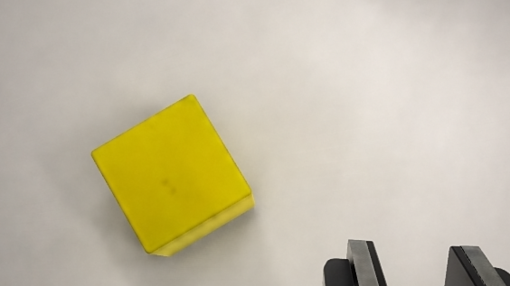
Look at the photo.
How far across, left or right, is the yellow block from the jaws?
left by 8.6cm
fingertips—pixel (500, 38) distance?
18.9cm
Checking alignment with pixel (233, 193): does the arm go left or right?
left
Report the depth value at the yellow block.
24.7cm
In the approach direction, what's the distance between the fingertips and pixel (233, 193)?
8.1cm
